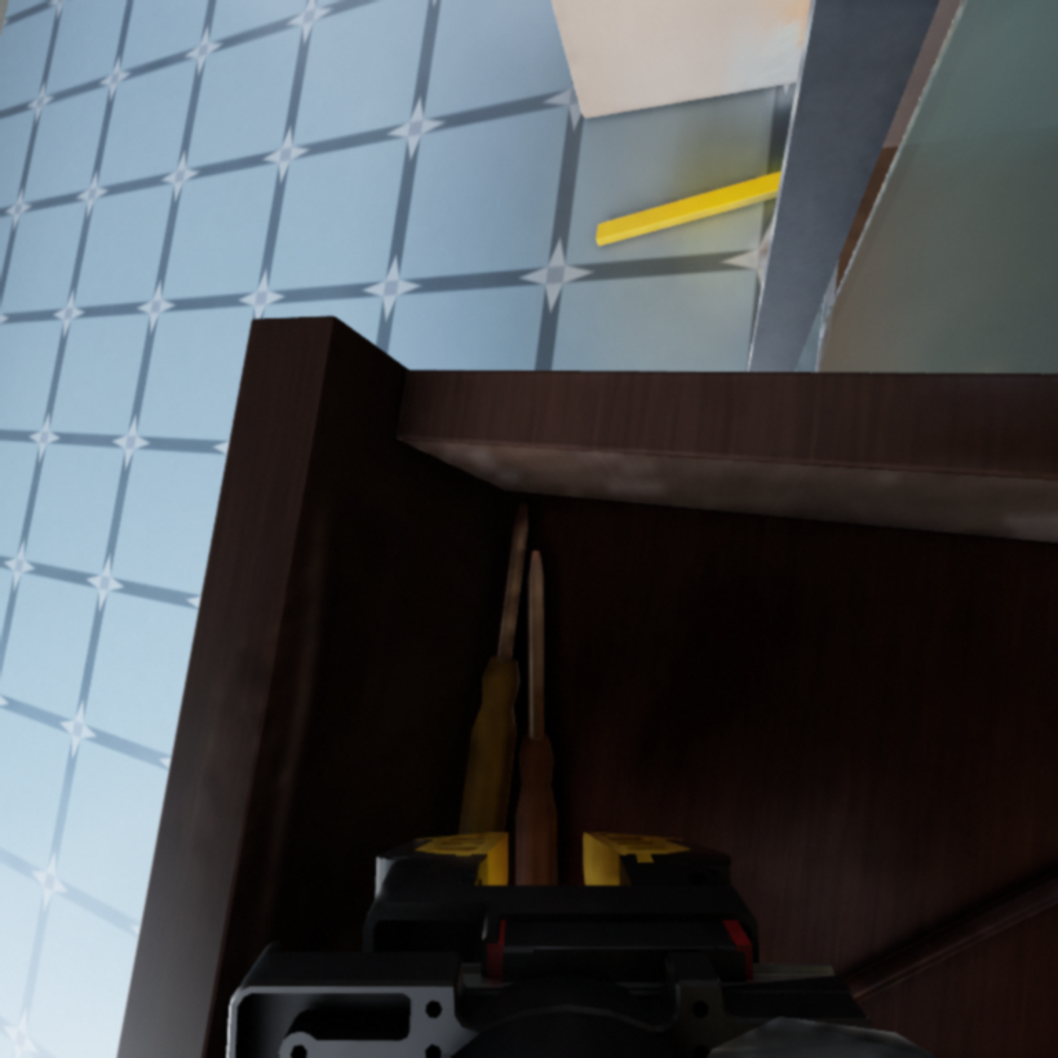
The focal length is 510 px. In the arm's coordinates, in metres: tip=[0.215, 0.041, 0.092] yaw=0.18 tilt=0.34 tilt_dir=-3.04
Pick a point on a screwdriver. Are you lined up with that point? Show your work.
Screwdriver: at (539, 794)
Spot straight below the gripper: (565, 821)
Error right in the image ≈ -0.006 m
Error up in the image ≈ 0.013 m
Image right, in the arm's axes = (cos(yaw), sin(yaw)) = (cos(0.18), sin(0.18)) = (0.984, 0.179)
Image up, in the arm's axes = (-sin(yaw), cos(yaw)) = (-0.179, 0.984)
Move = error right × image right + error up × image up = -0.006 × (0.984, 0.179) + 0.013 × (-0.179, 0.984) = (-0.008, 0.012) m
Target = tip + move = (0.215, 0.041) + (-0.008, 0.012) = (0.207, 0.053) m
Length of the move = √((-0.008)² + 0.012²) = 0.014 m
Lined up (within 0.02 m)? 0.014 < 0.02, so yes
